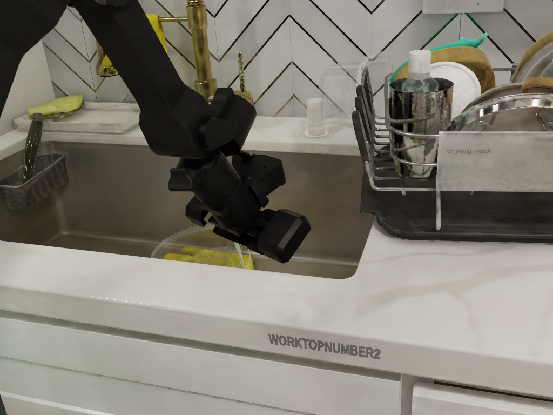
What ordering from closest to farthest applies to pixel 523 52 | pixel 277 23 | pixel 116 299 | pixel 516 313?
pixel 516 313 < pixel 116 299 < pixel 523 52 < pixel 277 23

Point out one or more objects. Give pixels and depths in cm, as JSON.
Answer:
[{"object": "sink caddy", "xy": [32, 190], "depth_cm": 104.7}, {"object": "dish rack", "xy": [454, 166], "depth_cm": 58.2}, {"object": "yellow sponge", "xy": [74, 105], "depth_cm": 119.5}, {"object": "gold faucet", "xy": [198, 7], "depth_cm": 97.2}]

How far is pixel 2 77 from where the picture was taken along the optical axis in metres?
0.380

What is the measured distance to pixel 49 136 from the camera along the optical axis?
1.135 m

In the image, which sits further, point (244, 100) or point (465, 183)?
point (244, 100)

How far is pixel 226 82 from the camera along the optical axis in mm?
1128

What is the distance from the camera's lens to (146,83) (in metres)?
0.539

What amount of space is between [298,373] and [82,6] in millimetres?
386

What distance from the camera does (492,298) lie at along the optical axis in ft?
1.751

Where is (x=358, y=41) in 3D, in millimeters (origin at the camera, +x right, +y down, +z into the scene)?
(147, -296, 1016)

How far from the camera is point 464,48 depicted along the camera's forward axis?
0.697 metres

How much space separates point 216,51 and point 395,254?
2.136ft

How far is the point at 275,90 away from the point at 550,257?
0.650m

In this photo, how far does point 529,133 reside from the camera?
21.90 inches

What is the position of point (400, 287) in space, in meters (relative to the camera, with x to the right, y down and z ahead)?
(0.123, 0.079, 0.560)

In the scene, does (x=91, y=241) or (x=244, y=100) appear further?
(x=91, y=241)

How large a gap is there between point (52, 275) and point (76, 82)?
28.58 inches

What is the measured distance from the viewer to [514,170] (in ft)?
1.880
